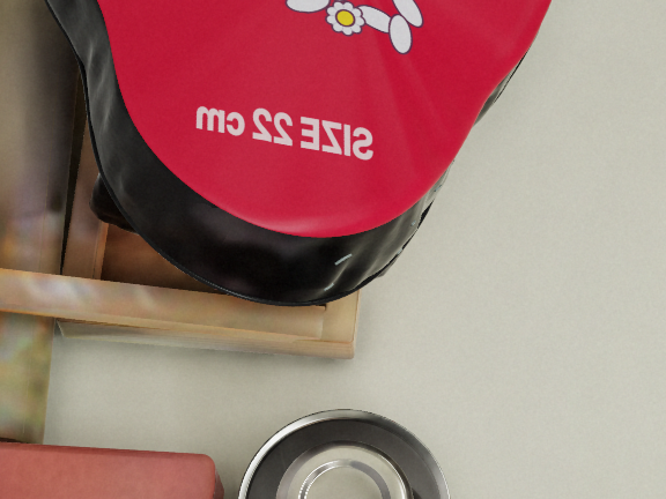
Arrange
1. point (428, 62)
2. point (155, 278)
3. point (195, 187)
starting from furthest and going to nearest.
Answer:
point (155, 278)
point (428, 62)
point (195, 187)

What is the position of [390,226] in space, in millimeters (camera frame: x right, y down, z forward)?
(20, -8, 878)

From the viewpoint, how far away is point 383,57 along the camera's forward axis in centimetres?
90.4

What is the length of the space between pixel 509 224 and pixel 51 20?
7.73 inches

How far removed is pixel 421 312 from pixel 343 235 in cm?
12.2

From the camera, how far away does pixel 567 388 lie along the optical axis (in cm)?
96.6

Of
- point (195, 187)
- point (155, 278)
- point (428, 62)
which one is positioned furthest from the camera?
point (155, 278)

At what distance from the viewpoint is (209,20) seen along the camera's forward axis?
89.1 cm

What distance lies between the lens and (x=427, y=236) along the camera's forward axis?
987 mm

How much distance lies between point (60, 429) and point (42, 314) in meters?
0.059

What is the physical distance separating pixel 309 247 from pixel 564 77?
0.187 metres

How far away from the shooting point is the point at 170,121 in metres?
0.865

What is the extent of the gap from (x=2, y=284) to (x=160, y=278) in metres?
0.081

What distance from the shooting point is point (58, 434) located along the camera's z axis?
0.964 metres

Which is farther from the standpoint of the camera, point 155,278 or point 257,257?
point 155,278

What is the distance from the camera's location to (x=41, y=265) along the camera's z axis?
3.125 feet

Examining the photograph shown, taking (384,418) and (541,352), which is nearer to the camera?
(384,418)

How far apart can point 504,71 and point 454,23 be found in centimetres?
2.6

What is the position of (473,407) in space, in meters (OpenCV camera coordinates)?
(0.054, 0.061, 0.965)

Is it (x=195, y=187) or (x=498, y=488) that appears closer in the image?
(x=195, y=187)

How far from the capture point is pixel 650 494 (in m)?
0.952

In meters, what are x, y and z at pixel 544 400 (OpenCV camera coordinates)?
(0.081, 0.058, 0.965)

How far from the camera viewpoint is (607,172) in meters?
0.994
